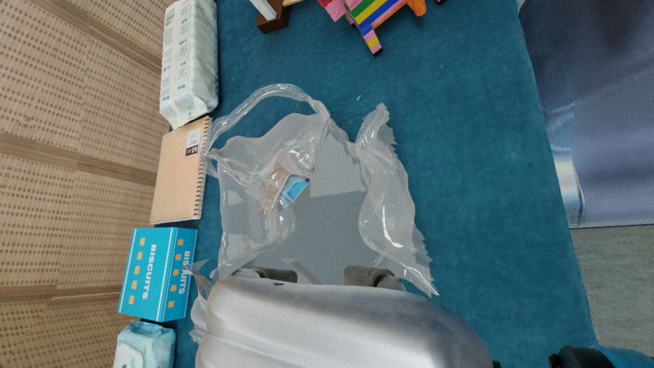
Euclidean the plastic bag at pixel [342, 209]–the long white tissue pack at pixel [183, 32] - 54.4 centimetres.
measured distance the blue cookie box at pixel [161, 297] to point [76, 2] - 113.3 centimetres.
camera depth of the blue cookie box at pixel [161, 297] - 48.1 centimetres.
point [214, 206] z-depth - 54.0 centimetres.
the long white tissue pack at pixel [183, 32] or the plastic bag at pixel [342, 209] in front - The plastic bag.
